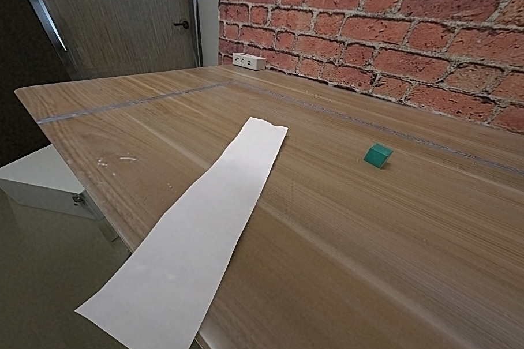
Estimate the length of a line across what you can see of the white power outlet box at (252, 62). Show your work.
Real span ≈ 15.4 cm
Edges: (232, 58), (265, 65)
Apparent span = √((265 − 232)² + (65 − 58)²) = 34 px
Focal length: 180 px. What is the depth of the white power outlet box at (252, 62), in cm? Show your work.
Depth = focal length × real span ÷ apparent span = 180 × 15.4 ÷ 34 = 81.5 cm
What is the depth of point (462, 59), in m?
0.459
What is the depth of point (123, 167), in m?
0.226
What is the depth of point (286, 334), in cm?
11.8
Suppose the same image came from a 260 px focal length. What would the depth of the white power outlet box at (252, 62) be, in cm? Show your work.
Depth = focal length × real span ÷ apparent span = 260 × 15.4 ÷ 34 = 117.8 cm
